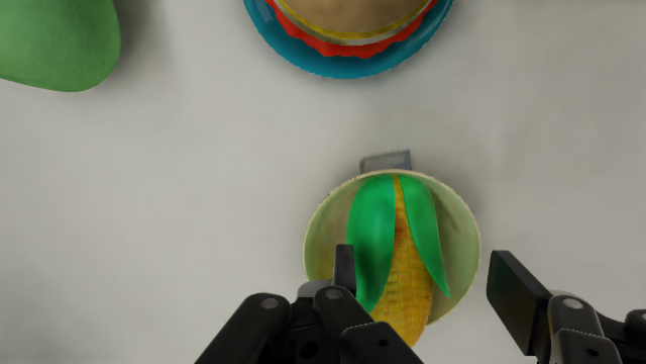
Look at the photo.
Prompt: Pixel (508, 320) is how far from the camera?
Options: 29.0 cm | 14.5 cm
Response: 14.5 cm

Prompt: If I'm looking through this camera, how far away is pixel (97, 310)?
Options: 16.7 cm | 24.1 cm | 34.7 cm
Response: 24.1 cm

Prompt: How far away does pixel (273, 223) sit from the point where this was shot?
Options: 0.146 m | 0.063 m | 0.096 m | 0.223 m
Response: 0.223 m

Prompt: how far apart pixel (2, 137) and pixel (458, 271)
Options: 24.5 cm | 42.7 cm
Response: 24.5 cm

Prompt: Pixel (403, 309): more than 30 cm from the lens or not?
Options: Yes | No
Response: No

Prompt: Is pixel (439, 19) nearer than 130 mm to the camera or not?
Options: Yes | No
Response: No

